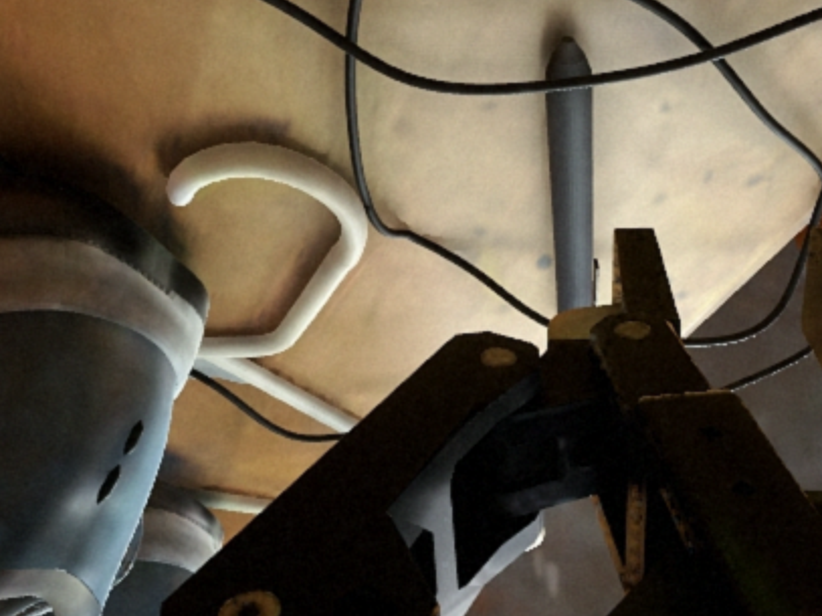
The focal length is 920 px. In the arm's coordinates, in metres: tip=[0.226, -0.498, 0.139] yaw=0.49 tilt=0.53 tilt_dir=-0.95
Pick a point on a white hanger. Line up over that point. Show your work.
White hanger: at (314, 176)
Going straight down, the gripper lands at: (658, 5)
Offset right in the image ≈ -0.088 m
Offset up in the image ≈ -0.044 m
Image right, in the arm's axes = (cos(yaw), sin(yaw)) = (cos(0.49), sin(0.49)) = (0.882, 0.471)
Image up, in the arm's axes = (-sin(yaw), cos(yaw)) = (-0.471, 0.882)
Move = offset right × image right + offset up × image up = -0.088 × (0.882, 0.471) + (-0.044) × (-0.471, 0.882) = (-0.057, -0.080) m
New position = tip + move = (0.226, -0.498) + (-0.057, -0.080) = (0.169, -0.578) m
Distance to move = √((-0.057)² + (-0.080)²) = 0.098 m
Lined up already (within 0.02 m)? 0.098 ≥ 0.02, so no
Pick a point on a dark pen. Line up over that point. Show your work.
Dark pen: at (568, 168)
Going straight down, the gripper lands at: (658, 5)
Offset right in the image ≈ -0.021 m
Offset up in the image ≈ -0.043 m
Image right, in the arm's axes = (cos(yaw), sin(yaw)) = (cos(0.49), sin(0.49)) = (0.882, 0.471)
Image up, in the arm's axes = (-sin(yaw), cos(yaw)) = (-0.471, 0.882)
Move = offset right × image right + offset up × image up = -0.021 × (0.882, 0.471) + (-0.043) × (-0.471, 0.882) = (0.002, -0.048) m
New position = tip + move = (0.226, -0.498) + (0.002, -0.048) = (0.228, -0.546) m
Distance to move = √(0.002² + (-0.048)²) = 0.048 m
Lined up already (within 0.02 m)? 0.048 ≥ 0.02, so no
